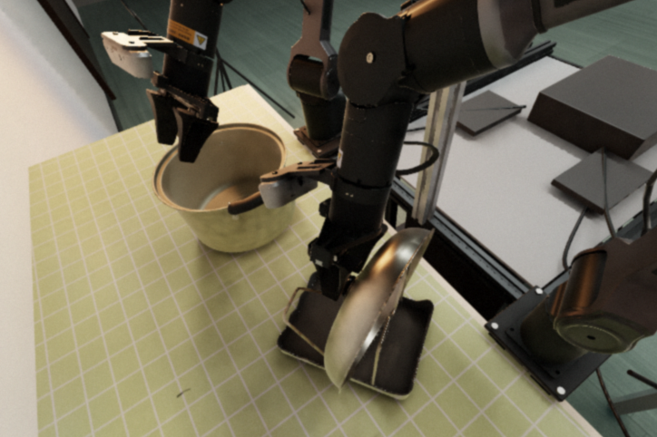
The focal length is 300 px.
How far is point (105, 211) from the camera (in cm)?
65.1
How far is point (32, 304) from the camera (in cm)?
53.2
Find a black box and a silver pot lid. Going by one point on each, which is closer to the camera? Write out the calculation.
Black box: at (637, 116), depth ≈ 60.8 cm
Silver pot lid: at (357, 324), depth ≈ 26.5 cm
Compare the depths: 26.5 < 60.8
Closer to the camera: silver pot lid
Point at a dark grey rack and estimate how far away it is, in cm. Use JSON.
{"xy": [388, 368], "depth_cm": 42.6}
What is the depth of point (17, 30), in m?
1.257
